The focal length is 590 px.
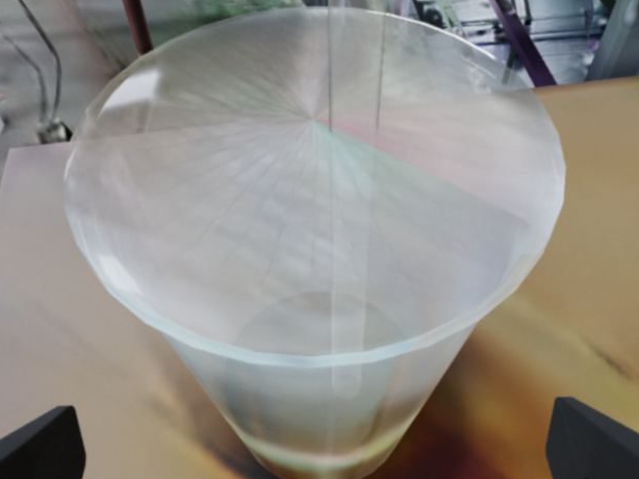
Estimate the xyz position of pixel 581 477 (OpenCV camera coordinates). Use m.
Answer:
(0.044, 0.040, 0.099)

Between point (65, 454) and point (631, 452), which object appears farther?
point (65, 454)

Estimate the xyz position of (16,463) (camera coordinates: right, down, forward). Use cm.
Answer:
(-4.5, 3.4, 8.8)

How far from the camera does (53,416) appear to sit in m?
0.102

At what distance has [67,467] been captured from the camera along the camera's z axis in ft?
0.344

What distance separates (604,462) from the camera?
91 millimetres

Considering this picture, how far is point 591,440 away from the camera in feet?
0.311

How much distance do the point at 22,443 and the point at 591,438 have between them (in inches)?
3.54

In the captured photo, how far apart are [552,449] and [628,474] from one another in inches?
1.06

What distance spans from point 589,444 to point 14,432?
9.3cm

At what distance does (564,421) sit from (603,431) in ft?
0.047

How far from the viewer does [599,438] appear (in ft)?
0.302

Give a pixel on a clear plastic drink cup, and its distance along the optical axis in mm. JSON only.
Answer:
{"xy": [259, 223], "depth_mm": 95}

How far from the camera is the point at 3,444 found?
9.0cm

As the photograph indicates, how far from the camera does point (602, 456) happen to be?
0.092m

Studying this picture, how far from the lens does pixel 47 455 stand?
97 millimetres
